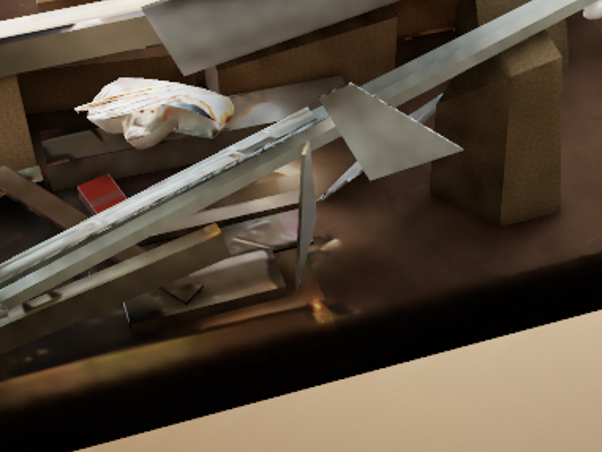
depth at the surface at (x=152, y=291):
2.1 m
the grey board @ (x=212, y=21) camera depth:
1.8 m
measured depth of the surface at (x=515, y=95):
2.0 m
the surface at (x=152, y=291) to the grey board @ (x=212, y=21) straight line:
0.5 m
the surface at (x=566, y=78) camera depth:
2.4 m
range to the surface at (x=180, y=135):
2.3 m
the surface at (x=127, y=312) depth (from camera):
2.1 m
